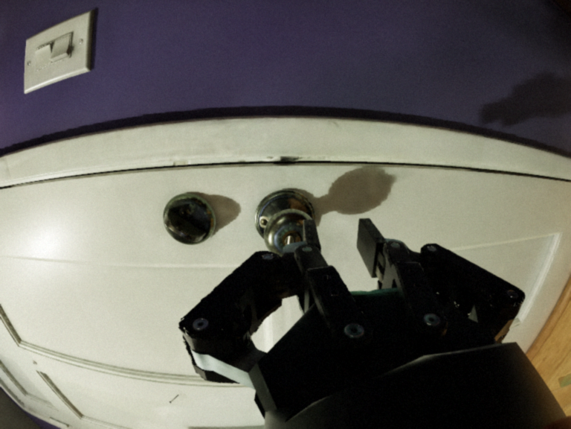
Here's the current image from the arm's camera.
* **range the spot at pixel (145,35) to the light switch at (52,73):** 13.5 centimetres
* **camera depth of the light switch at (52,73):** 20.0 centimetres
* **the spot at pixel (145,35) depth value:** 21.2 centimetres
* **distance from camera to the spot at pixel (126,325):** 36.8 centimetres
